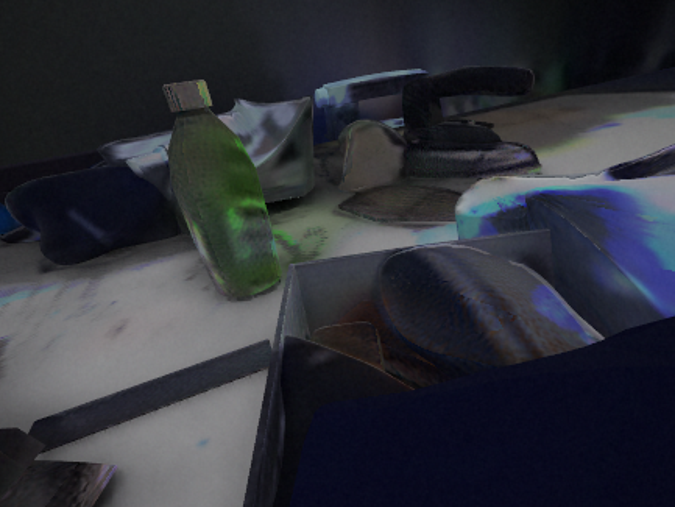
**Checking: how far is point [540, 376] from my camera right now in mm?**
78

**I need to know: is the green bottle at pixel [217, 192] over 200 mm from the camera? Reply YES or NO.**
YES

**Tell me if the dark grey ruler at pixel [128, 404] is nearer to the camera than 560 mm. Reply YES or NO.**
YES

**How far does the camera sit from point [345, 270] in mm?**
203

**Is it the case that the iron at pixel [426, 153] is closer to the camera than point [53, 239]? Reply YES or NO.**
NO

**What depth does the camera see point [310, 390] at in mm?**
130

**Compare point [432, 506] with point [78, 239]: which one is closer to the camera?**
point [432, 506]

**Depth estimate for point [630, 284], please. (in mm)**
141

